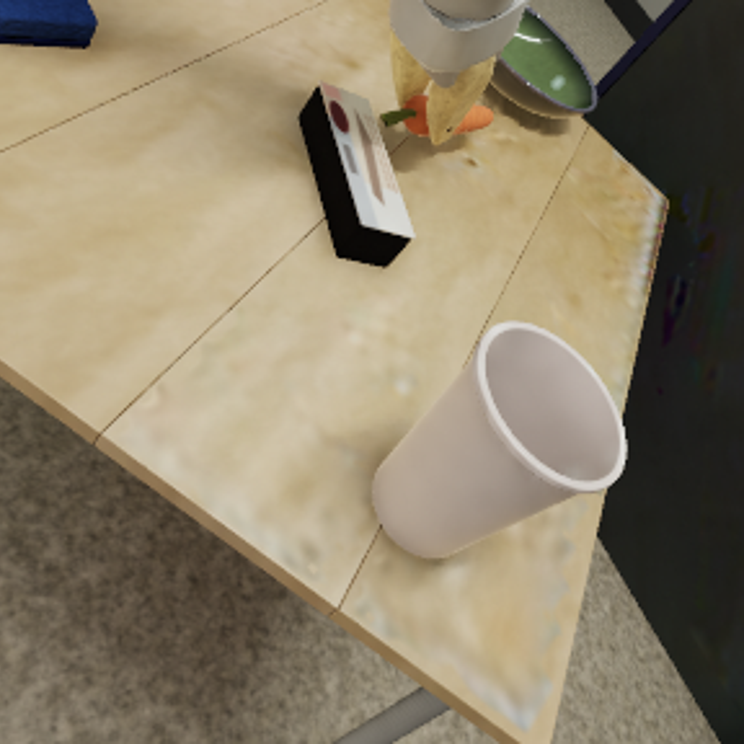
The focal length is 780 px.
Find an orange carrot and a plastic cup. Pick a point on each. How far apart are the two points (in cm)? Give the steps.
Orange carrot: pixel (404, 114), depth ≈ 65.1 cm
Plastic cup: pixel (489, 448), depth ≈ 38.5 cm
Offset in the image plane ≈ 25.8 cm
Depth offset = 65.1 - 38.5 = 26.6 cm
Distance = √(offset in the image plane² + depth offset²) = √(25.8² + 26.6²) = 37.1 cm
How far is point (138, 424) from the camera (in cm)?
40.5
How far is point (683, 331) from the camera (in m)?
1.161
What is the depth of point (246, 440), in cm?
44.0
